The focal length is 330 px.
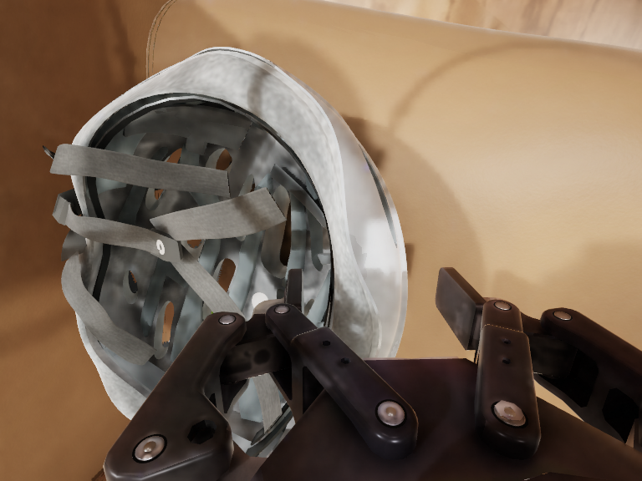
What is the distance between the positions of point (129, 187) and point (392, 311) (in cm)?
18.5

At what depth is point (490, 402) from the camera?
7.3 cm

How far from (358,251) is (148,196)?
177 mm

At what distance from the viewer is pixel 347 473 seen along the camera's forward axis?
63 mm

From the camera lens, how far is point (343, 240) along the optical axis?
0.124 meters

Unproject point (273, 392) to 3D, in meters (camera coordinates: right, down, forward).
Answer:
(-0.026, 0.083, 0.179)

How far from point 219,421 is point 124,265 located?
0.205m

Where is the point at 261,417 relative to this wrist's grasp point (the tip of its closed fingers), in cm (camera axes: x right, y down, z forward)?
(-6.4, 9.5, 4.6)

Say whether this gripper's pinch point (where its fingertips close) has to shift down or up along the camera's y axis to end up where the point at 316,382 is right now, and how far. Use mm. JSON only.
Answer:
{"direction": "down", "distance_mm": 21}

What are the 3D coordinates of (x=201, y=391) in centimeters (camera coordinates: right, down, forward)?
(-2.9, 3.7, 8.1)

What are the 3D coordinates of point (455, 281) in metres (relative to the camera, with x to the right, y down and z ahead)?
(0.060, 0.018, 0.146)

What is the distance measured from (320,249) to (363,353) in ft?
0.354

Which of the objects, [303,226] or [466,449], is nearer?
[466,449]

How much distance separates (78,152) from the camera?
162mm

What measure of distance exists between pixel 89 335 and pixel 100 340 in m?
0.012

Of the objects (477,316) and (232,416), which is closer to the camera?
(477,316)

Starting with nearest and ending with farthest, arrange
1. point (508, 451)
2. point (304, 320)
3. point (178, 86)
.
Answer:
point (508, 451) → point (304, 320) → point (178, 86)

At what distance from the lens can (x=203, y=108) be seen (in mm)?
183

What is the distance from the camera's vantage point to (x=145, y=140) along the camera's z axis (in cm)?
20.2

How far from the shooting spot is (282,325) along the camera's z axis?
10.7 centimetres

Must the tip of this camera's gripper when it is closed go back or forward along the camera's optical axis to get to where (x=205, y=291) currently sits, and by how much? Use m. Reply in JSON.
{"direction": "forward", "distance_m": 0.034}

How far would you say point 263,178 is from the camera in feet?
0.758

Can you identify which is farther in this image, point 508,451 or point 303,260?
point 303,260

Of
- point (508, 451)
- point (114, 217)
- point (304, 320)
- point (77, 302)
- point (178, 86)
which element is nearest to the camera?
point (508, 451)

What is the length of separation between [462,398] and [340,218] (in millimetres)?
69

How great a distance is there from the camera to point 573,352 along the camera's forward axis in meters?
0.112

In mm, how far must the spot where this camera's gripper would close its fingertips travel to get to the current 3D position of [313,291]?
80
